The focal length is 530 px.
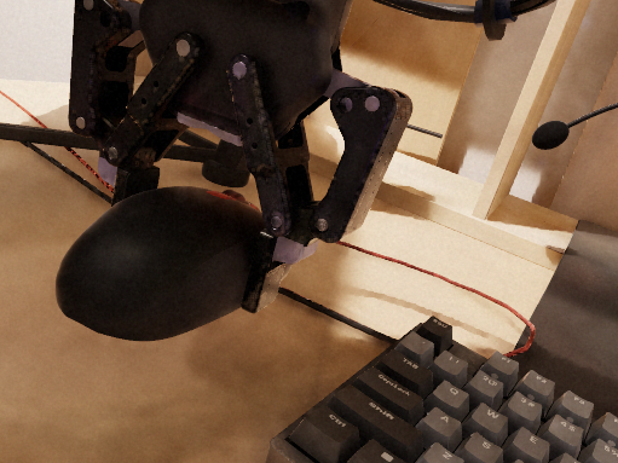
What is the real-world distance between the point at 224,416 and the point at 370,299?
0.174m

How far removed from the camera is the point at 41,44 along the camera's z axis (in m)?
1.247

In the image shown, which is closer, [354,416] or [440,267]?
[354,416]

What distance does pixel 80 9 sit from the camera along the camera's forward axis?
22.4cm

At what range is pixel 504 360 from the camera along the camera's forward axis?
26.2 cm

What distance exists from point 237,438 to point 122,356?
71mm

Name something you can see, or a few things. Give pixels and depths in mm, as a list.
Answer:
- computer mouse (174, 265): 196 mm
- black cable (359, 327): 332 mm
- black microphone stand (552, 134): 484 mm

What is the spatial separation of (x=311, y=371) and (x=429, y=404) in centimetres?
7.3

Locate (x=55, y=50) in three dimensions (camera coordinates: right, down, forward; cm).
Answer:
(-55.8, -39.8, 123.3)

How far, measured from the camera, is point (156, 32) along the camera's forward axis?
21.5 centimetres

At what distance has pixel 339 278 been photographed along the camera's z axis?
402 mm

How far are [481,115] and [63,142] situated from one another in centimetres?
63.0

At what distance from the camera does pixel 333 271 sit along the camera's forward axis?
1.349 ft

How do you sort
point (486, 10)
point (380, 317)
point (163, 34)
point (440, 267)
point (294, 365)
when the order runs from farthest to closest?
1. point (440, 267)
2. point (380, 317)
3. point (294, 365)
4. point (486, 10)
5. point (163, 34)

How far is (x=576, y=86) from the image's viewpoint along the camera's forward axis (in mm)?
793

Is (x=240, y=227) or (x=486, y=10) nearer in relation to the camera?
(x=240, y=227)

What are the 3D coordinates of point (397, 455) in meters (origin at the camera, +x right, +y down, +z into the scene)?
(0.034, 0.086, 0.199)

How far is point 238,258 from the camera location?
21.7 centimetres
